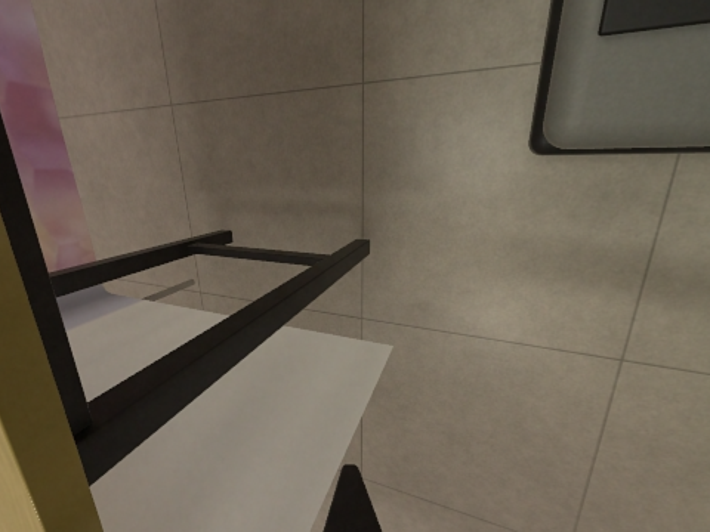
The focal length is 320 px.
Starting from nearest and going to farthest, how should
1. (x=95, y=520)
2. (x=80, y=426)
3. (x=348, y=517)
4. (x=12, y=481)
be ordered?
(x=348, y=517)
(x=12, y=481)
(x=95, y=520)
(x=80, y=426)

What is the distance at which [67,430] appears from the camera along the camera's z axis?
0.156 meters

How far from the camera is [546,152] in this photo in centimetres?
57.1

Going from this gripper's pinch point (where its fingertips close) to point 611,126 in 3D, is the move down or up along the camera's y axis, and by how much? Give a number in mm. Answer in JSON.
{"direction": "up", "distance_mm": 264}

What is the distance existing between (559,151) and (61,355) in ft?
2.305

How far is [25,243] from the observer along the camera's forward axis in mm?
183

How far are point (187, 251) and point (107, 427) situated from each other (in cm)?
66.9

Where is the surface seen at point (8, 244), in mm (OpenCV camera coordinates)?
(-147, -9, 128)

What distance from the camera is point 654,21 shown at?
41.0 cm

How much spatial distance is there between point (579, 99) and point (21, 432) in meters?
0.645

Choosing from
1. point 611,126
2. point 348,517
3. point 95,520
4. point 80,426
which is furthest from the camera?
point 611,126

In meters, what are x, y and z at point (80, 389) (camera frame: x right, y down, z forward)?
(-0.196, 0.088, 0.219)

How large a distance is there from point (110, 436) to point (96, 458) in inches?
0.59

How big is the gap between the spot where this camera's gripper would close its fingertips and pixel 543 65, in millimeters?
674

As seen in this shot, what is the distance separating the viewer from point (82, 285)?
59.6 cm

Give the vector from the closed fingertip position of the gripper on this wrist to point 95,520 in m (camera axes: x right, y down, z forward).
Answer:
(-0.145, 0.075, 0.070)

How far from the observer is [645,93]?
1.433ft

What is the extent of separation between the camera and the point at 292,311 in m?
0.478

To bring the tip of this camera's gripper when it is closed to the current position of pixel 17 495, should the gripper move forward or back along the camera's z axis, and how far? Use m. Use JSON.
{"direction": "forward", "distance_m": 0.046}

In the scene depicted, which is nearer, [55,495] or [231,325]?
[55,495]

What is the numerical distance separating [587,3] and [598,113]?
5.48 inches

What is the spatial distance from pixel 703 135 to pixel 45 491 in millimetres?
731

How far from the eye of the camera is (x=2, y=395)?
0.131 metres

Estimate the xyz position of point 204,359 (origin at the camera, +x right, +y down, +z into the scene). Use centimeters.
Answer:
(-15.4, 9.5, 31.7)

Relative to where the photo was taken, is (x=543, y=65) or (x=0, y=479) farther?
(x=543, y=65)

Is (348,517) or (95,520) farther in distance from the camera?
(95,520)

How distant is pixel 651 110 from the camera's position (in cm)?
43.9
